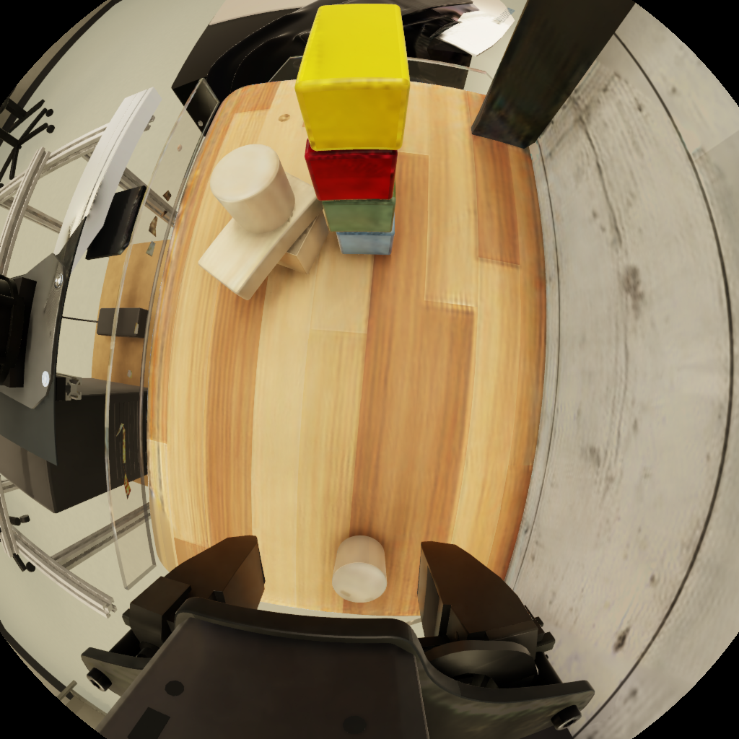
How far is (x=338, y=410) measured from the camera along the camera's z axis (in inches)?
6.56

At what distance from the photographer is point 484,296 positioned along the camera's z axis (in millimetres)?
168

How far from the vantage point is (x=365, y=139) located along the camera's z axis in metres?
0.075

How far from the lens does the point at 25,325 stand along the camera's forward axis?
137 millimetres

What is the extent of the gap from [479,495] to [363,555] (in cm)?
7.5

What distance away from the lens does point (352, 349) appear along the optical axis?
16.7 centimetres

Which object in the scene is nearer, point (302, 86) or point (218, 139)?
point (302, 86)

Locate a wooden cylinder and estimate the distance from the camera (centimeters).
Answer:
(361, 554), 14.3 centimeters

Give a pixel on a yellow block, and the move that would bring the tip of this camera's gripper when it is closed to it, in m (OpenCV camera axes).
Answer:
[343, 39], offset (0.002, -0.160, -0.035)

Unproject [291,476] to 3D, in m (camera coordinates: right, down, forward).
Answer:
(-0.044, 0.060, 0.166)

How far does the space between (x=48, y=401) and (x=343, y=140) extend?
0.254 m

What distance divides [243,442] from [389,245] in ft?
0.444

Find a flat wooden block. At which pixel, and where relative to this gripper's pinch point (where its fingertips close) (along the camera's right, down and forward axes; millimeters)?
(250, 253), offset (-42, -116, 35)

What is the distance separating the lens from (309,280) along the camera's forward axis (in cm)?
16.8

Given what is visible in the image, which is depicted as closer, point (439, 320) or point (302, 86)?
point (302, 86)

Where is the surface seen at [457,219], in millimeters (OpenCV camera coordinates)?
(53, -91, 169)

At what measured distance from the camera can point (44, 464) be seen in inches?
9.08

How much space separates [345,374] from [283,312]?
4.9 cm

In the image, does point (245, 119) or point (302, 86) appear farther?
point (245, 119)

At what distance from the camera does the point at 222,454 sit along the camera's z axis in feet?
0.545
